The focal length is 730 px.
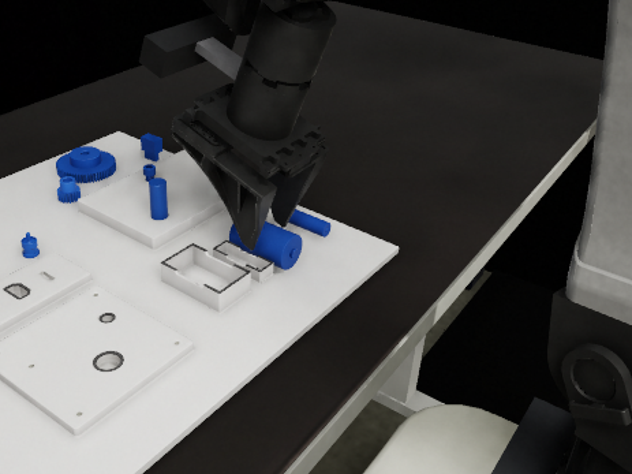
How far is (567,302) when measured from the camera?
391 millimetres

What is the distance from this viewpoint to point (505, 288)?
2.115 m

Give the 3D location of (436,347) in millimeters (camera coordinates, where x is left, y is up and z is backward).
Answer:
(-305, -281, -1878)

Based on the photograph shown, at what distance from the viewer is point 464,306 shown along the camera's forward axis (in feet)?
6.691

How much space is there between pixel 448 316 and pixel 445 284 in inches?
55.40

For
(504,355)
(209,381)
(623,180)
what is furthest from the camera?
(504,355)

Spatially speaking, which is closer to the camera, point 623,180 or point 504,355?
point 623,180

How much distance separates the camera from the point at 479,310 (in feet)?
6.629

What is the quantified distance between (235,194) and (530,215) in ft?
5.256

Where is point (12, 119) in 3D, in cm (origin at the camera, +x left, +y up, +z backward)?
(37.7, 14.6, -88.3)

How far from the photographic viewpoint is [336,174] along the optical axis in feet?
2.669

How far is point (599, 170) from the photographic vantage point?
1.186ft

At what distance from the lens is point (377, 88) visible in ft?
3.439

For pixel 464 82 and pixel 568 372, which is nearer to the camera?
pixel 568 372

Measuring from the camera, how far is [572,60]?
1206 mm

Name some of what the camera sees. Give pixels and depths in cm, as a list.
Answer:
- large blue disc gear (81, 159): 74.7 cm
- long thin blue rod (296, 217): 69.3 cm

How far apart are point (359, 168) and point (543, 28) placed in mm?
1199

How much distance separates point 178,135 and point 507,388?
4.543 feet
